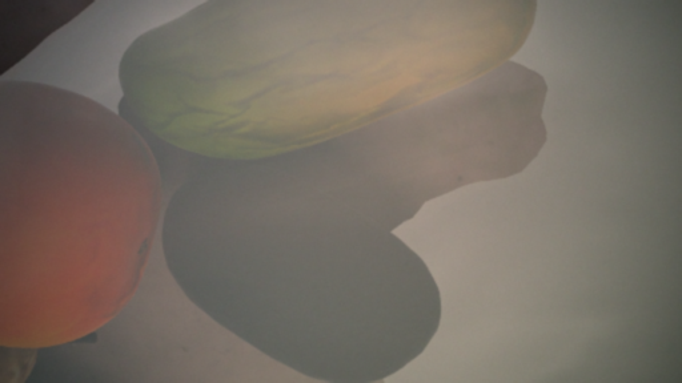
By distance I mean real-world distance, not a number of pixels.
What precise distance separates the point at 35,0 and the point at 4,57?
0.075ft

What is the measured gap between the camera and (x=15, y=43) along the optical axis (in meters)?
0.234

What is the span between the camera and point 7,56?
0.235 m

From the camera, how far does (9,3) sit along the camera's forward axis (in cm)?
23.0

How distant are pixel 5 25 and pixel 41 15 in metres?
0.013

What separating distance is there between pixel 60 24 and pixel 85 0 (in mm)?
12

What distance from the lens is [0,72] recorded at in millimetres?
237

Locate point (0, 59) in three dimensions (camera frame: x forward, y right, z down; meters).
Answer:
(0.236, -0.115, -0.045)

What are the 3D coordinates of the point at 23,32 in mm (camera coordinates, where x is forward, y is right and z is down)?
(233, -106, -53)

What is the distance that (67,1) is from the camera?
0.229 m

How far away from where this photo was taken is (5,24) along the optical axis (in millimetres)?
232

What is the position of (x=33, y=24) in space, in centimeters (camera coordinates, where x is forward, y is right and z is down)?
(23.2, -10.2, -5.5)

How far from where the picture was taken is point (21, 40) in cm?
23.4

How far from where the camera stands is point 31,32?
23.3 cm

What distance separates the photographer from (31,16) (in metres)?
0.231
